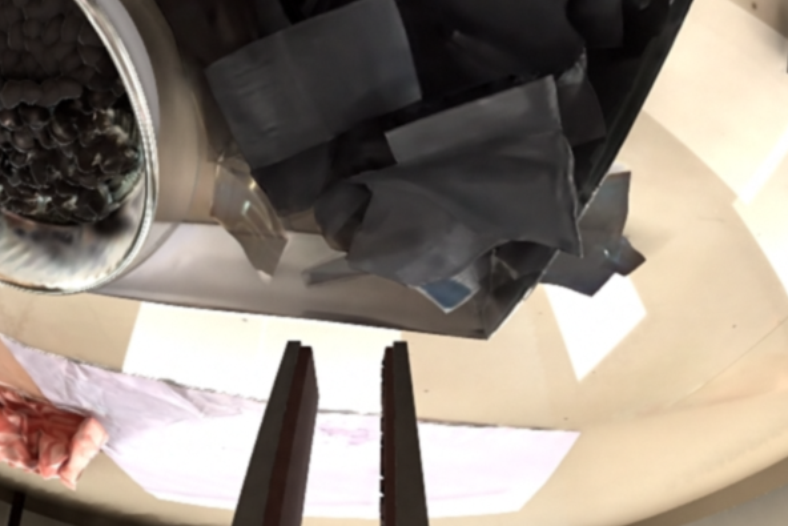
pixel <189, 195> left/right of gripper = left
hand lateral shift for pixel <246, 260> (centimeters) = left: 6.9
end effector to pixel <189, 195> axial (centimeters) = 12.9
